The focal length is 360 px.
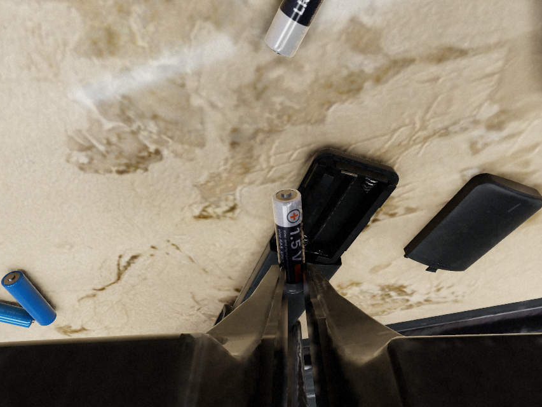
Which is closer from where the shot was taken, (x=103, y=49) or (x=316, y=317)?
(x=316, y=317)

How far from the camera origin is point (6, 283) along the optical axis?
192mm

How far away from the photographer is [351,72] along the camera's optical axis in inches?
4.77

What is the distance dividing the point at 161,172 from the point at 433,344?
5.33 inches

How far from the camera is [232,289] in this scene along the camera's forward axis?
0.213m

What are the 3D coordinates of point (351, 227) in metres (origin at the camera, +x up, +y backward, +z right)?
(-0.011, -0.160, 0.036)

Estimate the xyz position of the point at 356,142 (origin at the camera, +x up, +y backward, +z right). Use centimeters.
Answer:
(2.4, -14.1, 3.4)

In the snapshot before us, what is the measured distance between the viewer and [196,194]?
0.160m

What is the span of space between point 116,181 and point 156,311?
0.108 m

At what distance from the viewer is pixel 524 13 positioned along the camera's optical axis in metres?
0.108

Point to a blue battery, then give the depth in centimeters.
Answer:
(30,303), 20.4 centimeters

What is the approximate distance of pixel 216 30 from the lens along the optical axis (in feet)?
0.368

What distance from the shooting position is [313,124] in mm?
135

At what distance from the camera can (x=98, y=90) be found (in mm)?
126

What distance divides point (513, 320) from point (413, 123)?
205mm

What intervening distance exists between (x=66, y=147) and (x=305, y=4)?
0.347ft

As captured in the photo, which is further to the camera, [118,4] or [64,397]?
[118,4]

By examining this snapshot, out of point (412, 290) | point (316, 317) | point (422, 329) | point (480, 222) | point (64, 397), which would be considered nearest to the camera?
point (64, 397)
